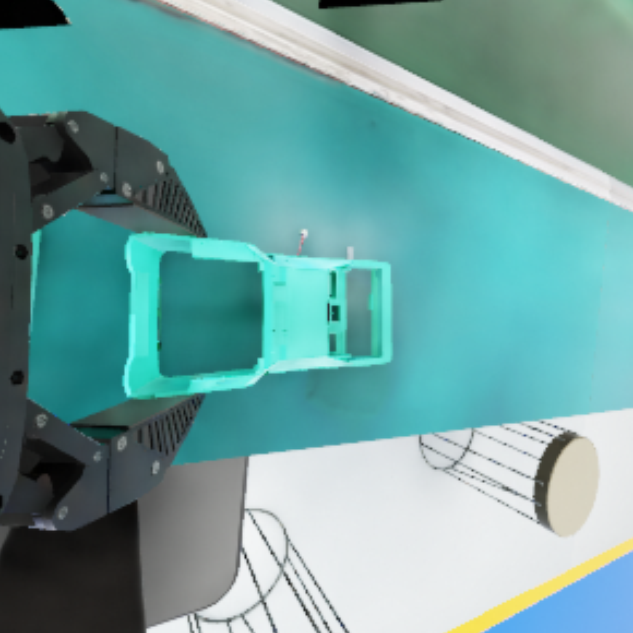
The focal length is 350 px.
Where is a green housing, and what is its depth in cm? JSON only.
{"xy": [321, 284], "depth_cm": 23.8}
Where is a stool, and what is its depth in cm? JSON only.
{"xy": [553, 505], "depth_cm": 100.3}
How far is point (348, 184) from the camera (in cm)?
29.6
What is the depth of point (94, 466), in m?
0.108
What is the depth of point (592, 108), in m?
0.485
